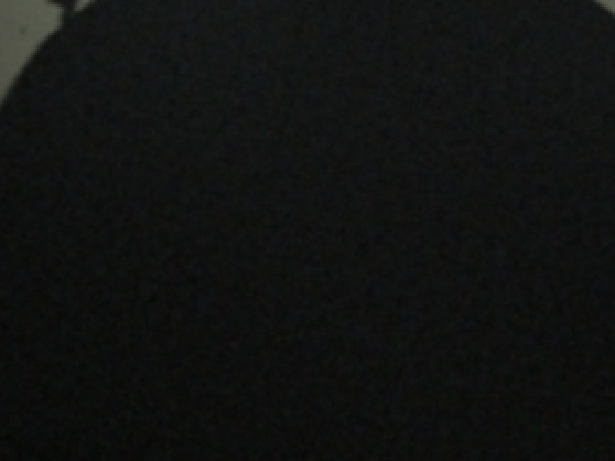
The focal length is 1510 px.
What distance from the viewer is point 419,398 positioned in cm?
7.9

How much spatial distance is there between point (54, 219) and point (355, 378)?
2.0 centimetres

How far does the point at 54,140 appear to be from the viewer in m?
0.088

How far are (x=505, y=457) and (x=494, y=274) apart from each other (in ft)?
0.036

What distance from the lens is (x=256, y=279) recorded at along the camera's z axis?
83mm

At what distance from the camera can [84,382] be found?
80 millimetres

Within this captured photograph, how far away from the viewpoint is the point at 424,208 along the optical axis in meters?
0.086

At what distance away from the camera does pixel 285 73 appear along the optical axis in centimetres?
9.1

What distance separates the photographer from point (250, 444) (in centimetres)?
7.8

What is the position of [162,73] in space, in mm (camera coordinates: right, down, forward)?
(-9, -9, 91)

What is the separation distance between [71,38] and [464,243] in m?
0.028

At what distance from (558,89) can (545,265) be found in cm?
1.2

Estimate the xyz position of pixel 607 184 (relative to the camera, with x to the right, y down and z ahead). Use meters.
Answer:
(0.017, -0.003, 0.086)

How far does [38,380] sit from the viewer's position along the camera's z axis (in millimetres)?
80

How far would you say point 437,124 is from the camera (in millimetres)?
89

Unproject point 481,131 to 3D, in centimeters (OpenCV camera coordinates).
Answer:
(1.0, -0.6, 8.8)
